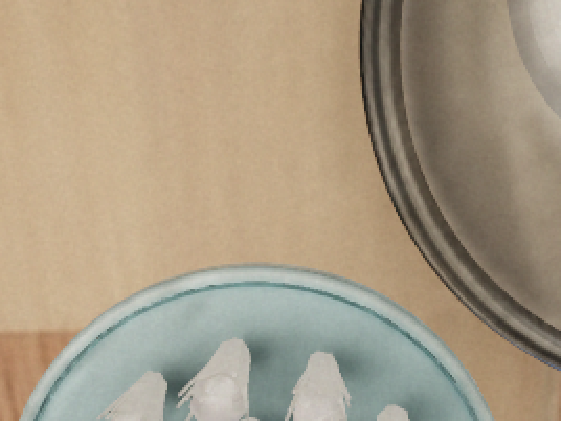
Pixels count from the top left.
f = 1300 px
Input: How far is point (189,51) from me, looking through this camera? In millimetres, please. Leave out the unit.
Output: 169
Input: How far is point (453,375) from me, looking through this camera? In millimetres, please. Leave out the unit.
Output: 101
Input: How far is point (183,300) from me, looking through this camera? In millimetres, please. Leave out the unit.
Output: 101
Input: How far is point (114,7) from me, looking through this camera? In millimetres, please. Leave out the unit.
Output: 166
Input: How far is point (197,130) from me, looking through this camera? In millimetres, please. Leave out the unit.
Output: 175
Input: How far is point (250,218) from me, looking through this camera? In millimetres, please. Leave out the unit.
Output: 181
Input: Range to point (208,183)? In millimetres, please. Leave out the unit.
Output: 179
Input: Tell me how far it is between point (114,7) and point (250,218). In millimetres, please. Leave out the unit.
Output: 35
